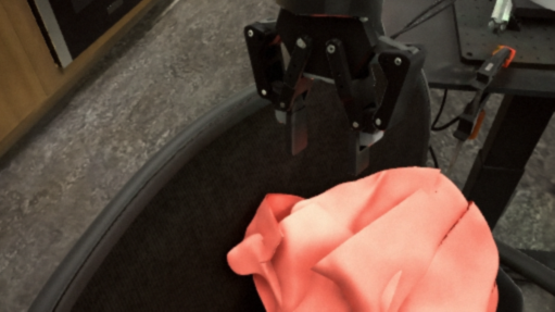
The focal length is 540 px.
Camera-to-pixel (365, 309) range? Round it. 0.4 metres
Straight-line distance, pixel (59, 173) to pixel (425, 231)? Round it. 1.4 metres
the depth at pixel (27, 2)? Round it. 1.6 metres
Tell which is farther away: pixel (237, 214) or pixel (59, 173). Pixel (59, 173)
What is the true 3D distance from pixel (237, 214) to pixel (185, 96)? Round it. 1.5 metres
